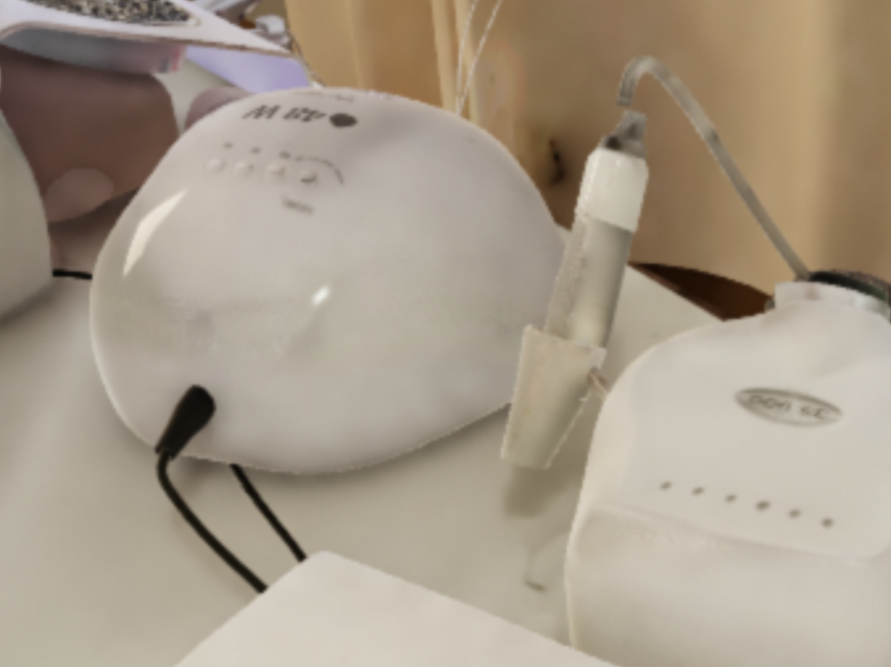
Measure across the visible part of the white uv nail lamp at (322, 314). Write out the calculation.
Actual size ≈ 15.8 cm
Opposite edges: (306, 474), (347, 87)
Apparent size = √((347 - 306)² + (474 - 87)²) = 389 px
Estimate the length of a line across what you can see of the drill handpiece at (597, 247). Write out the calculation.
Actual size ≈ 8.0 cm
Opposite edges: (574, 342), (632, 110)
Apparent size = √((632 - 574)² + (342 - 110)²) = 239 px
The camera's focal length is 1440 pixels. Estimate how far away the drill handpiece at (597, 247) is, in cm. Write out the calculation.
Distance from the camera = focal length · actual size / apparent size = 1440 · 8.0 / 239 = 48.2 cm
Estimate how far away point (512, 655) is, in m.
0.408
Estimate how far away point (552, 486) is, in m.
0.546
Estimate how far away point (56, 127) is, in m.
0.675
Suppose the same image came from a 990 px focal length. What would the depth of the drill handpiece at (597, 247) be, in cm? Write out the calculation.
Distance from the camera = focal length · actual size / apparent size = 990 · 8.0 / 239 = 33.1 cm
